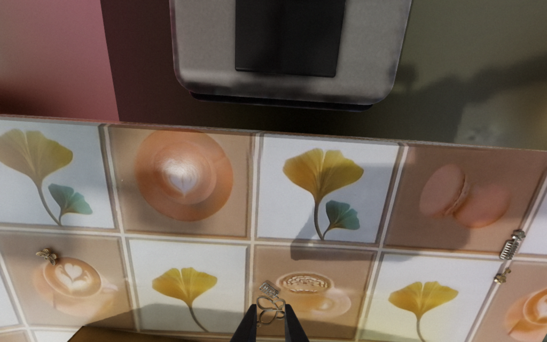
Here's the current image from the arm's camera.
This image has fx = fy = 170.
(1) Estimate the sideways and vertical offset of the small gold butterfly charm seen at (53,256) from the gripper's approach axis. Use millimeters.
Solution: left 174; up 12
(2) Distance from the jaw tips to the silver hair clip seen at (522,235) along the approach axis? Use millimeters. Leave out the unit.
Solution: 31
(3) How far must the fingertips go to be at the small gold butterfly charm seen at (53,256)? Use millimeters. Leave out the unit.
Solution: 178
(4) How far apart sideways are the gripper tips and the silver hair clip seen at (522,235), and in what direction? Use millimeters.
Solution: right 187
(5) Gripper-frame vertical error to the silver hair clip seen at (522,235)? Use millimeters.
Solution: up 32
